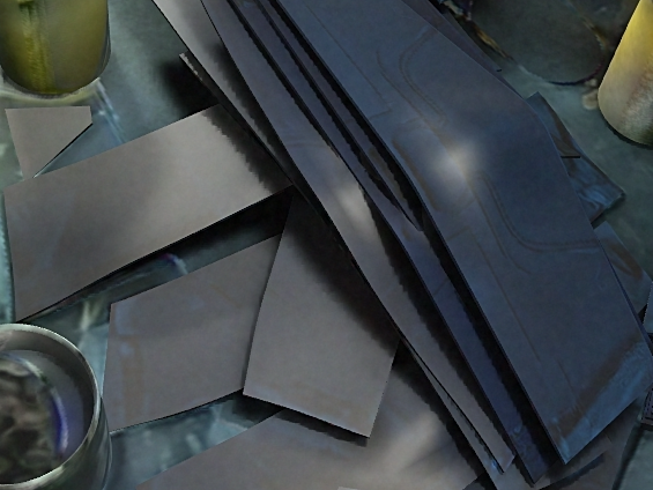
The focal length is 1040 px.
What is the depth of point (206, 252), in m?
0.594
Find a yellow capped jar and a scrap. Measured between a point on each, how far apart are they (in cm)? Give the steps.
Yellow capped jar: pixel (52, 4), depth: about 57.2 cm
Scrap: pixel (56, 132), depth: about 62.6 cm
Offset in the image plane: about 5.8 cm
Depth offset = 62.6 - 57.2 = 5.4 cm
Total distance = sqrt(offset in the image plane^2 + depth offset^2) = sqrt(5.8^2 + 5.4^2) = 7.9 cm
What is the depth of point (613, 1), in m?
0.690
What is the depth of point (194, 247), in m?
0.595
